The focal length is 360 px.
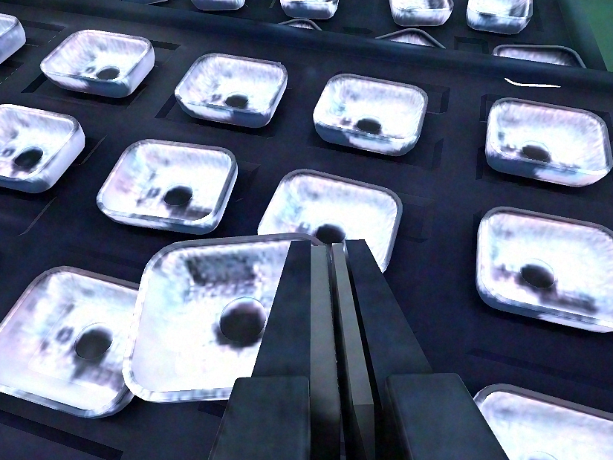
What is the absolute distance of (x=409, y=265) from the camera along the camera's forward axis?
11.8cm

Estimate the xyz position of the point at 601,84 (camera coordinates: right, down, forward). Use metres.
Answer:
(0.134, -0.066, 0.164)

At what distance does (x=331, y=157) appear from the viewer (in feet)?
0.482

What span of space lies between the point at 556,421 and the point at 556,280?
0.044 metres

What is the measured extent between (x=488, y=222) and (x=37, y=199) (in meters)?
0.165

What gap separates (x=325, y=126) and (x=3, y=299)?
0.123 metres

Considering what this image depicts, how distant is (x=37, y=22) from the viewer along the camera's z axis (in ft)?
0.692

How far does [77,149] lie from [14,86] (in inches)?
2.70

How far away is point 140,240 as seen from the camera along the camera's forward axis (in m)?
0.129

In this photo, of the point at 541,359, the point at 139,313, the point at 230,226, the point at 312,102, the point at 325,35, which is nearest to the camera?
the point at 139,313

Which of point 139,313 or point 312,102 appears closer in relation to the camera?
point 139,313

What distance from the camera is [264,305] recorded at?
0.085 m

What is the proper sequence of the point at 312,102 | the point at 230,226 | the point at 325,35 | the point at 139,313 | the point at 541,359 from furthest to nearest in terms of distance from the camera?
the point at 325,35 → the point at 312,102 → the point at 230,226 → the point at 541,359 → the point at 139,313

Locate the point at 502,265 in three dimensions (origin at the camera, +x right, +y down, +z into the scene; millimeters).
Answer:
(64, 12, 115)

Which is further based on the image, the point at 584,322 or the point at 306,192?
the point at 306,192

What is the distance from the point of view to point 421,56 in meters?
0.178

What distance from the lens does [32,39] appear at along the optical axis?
0.669 ft

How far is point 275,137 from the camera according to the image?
0.506ft

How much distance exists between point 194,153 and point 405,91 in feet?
0.298

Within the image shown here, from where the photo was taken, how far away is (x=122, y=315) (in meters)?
0.109

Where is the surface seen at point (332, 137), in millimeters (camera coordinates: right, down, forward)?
(10, -36, 144)

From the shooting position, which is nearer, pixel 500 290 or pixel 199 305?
pixel 199 305

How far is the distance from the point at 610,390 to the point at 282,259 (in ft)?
0.320
